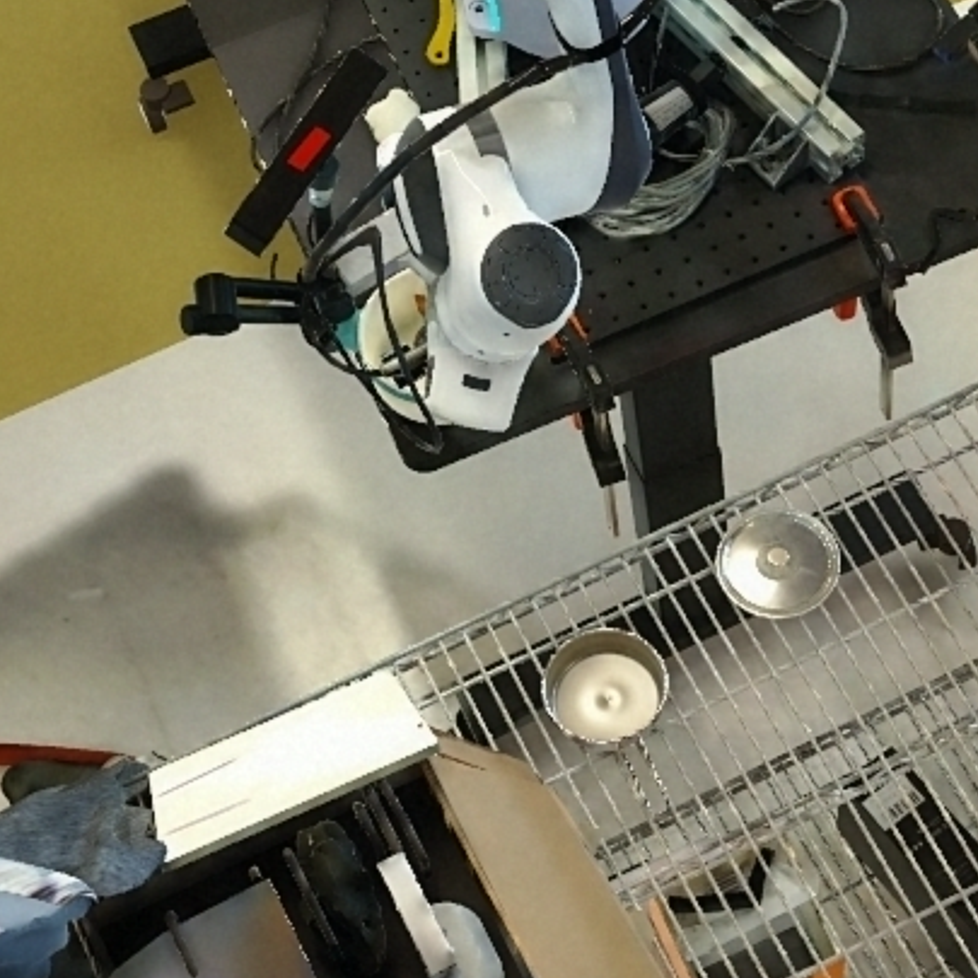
Relative to the camera, the metal lid at <757, 551> sits at a depth of 2.1 meters.
A grasp on the metal lid at <757, 551> requires a jaw opening of about 0.1 meters.
